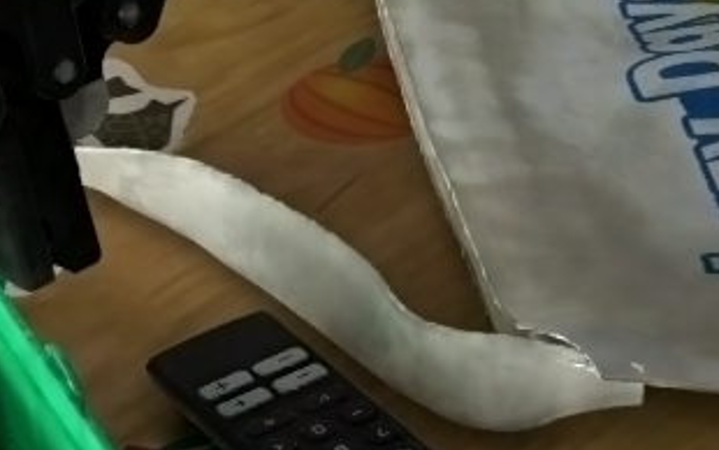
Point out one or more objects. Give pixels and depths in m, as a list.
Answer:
- tote bag (657, 165): 1.143 m

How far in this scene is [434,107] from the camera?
1.18 meters

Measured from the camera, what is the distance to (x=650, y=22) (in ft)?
3.97

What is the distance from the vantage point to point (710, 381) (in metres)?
1.05

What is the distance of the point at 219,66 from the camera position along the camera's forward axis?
123.3 centimetres

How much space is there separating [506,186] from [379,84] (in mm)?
93

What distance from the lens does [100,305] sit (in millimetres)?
1135

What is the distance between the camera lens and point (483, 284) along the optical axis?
1108 mm

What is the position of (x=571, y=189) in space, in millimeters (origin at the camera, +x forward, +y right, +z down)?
(1131, 55, -9)

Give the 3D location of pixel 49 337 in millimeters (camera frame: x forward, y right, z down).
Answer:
(1125, -80, 29)

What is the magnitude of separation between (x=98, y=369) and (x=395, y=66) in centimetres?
14.8

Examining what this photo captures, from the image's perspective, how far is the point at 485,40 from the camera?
47.56 inches

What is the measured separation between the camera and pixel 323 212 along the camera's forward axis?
3.800 ft

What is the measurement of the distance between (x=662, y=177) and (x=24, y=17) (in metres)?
0.30
